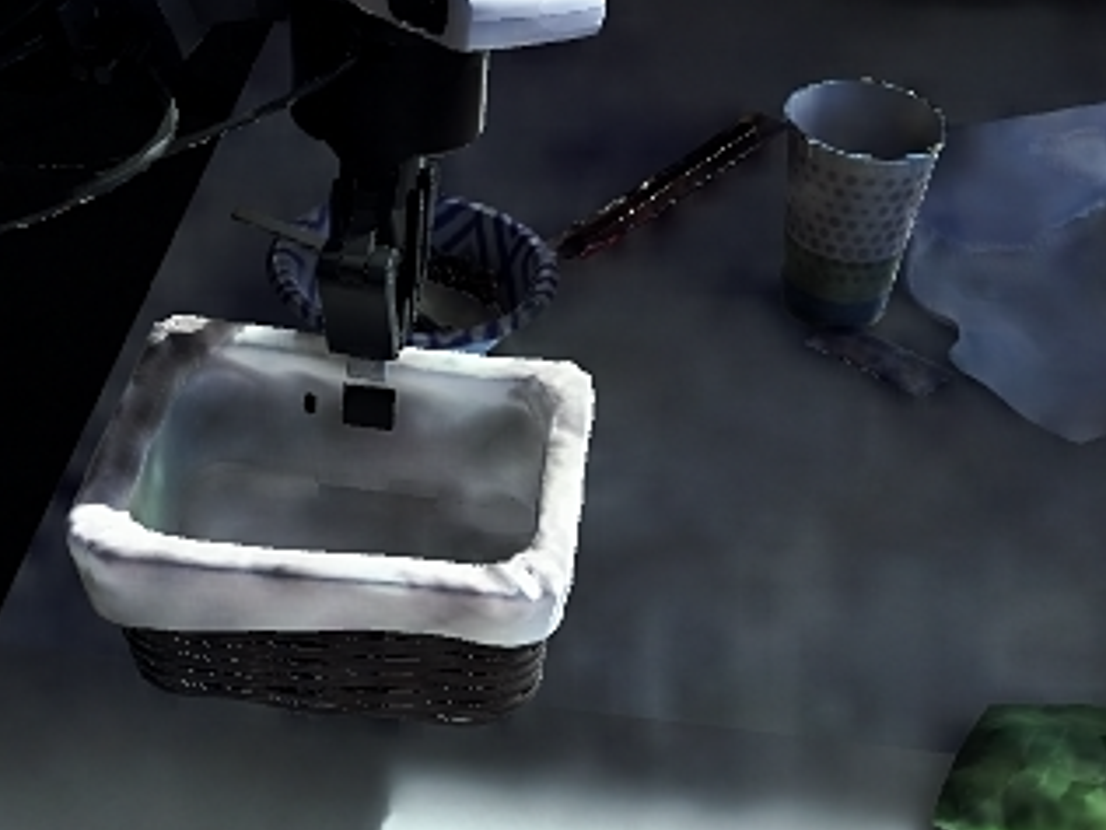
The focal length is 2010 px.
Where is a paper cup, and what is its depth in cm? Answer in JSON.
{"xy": [890, 127], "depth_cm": 111.1}
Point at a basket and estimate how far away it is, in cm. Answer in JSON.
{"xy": [260, 541], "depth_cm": 83.7}
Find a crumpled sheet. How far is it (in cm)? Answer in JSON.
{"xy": [1093, 323], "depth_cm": 116.2}
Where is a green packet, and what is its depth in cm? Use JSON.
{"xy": [1100, 782], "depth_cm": 85.3}
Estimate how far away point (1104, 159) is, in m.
1.18
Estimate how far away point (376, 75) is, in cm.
73.3
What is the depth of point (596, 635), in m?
0.92
